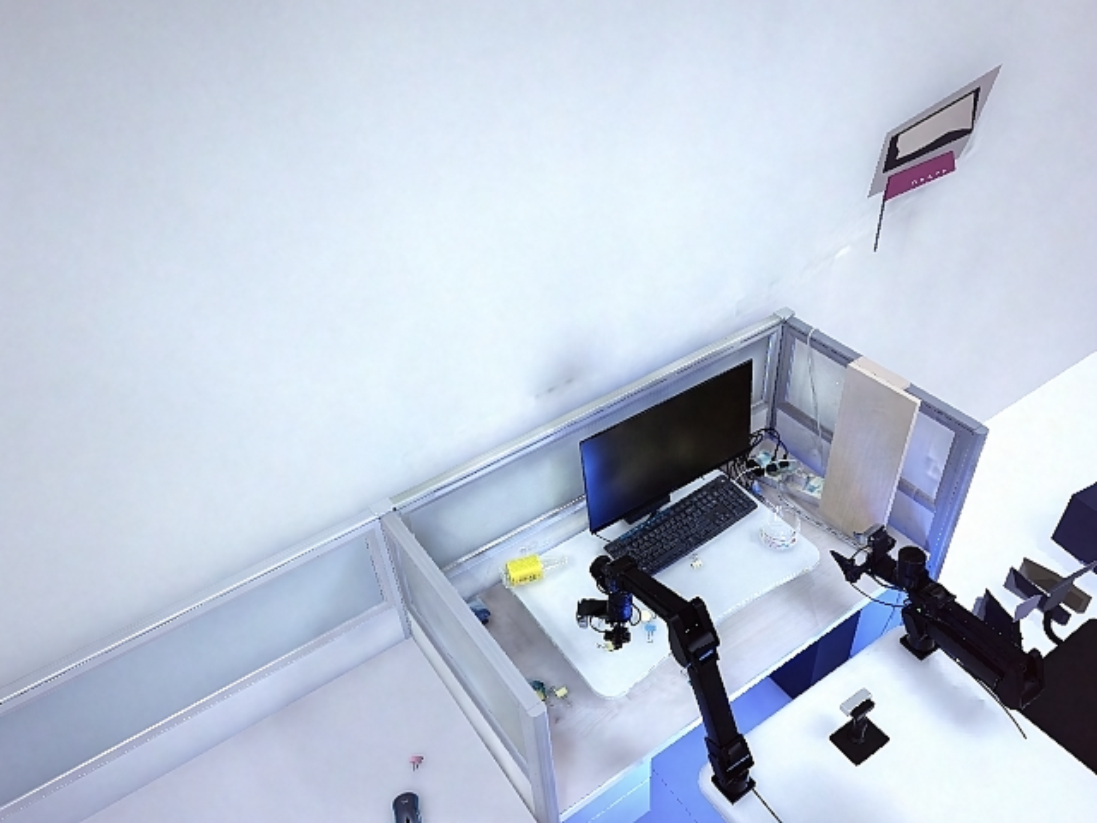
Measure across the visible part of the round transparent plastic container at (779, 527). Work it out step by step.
Physical size ≈ 12.5 cm
Edges: (779, 506), (779, 550)
Size in pixels = 550 − 506 = 44 px
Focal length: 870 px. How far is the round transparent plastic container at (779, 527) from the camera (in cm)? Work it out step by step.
Distance from the camera = focal length × physical size ÷ size in pixels = 870 × 12.5 ÷ 44 = 247.2 cm
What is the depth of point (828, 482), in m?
2.395
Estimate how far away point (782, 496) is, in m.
2.552
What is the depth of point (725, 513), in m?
2.404
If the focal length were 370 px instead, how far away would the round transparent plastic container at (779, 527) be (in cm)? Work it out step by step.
Distance from the camera = focal length × physical size ÷ size in pixels = 370 × 12.5 ÷ 44 = 105.1 cm
